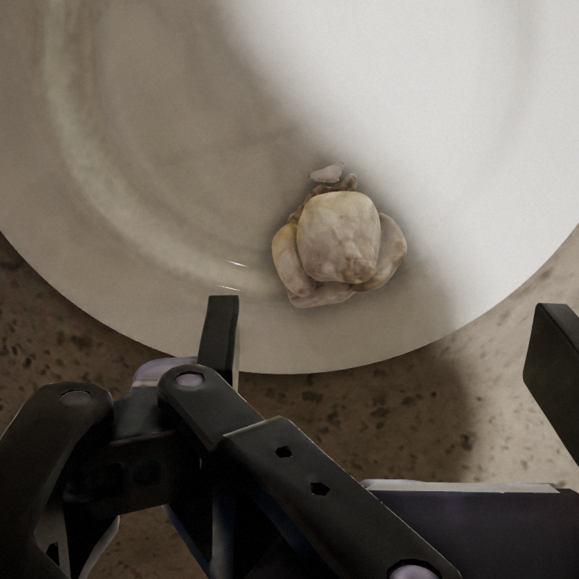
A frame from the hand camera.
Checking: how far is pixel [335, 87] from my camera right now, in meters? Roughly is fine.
Roughly 0.24 meters.
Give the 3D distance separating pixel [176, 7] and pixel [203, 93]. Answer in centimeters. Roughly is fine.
Roughly 3 centimeters.
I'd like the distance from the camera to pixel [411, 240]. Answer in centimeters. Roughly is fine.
Roughly 26 centimeters.
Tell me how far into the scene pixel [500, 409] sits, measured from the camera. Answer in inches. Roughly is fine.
Roughly 12 inches.
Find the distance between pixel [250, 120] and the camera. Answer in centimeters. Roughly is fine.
Roughly 24 centimeters.
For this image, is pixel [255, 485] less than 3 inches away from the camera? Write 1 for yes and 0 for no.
0
